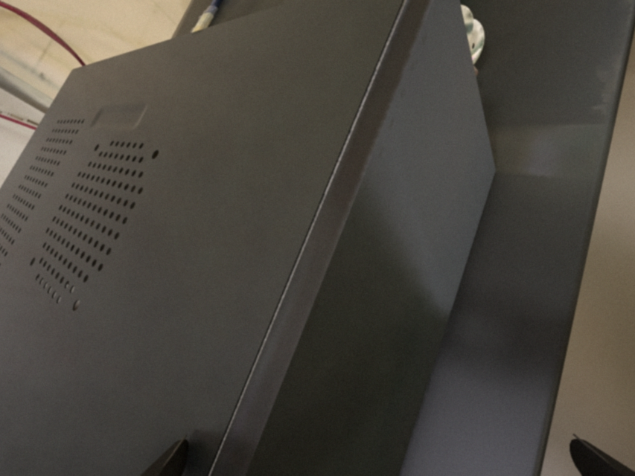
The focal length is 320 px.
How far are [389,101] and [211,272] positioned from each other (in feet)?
0.255

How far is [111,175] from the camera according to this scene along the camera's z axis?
0.178 metres

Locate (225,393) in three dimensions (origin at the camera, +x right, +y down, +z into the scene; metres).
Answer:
(-0.025, 0.042, 0.086)

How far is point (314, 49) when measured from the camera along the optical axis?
120 mm

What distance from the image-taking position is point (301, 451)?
0.093 metres

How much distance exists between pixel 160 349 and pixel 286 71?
0.111 meters

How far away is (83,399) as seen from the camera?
0.118 meters

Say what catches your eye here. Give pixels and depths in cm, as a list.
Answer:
- grey computer case (326,392): 9.7 cm
- dark grey panel (278,142): 11.2 cm

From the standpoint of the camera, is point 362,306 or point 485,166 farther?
point 485,166

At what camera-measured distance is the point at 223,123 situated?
135 mm

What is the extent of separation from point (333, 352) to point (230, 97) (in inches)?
4.50

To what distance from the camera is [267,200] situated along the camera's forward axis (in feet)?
0.341

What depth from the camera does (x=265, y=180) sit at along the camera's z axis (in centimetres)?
10.8

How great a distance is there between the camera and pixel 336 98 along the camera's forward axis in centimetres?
10.4

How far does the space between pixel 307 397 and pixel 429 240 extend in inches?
3.44

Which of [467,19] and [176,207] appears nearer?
[176,207]

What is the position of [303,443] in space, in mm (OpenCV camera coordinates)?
(-4, 60, 93)

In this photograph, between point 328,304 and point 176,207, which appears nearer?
point 328,304
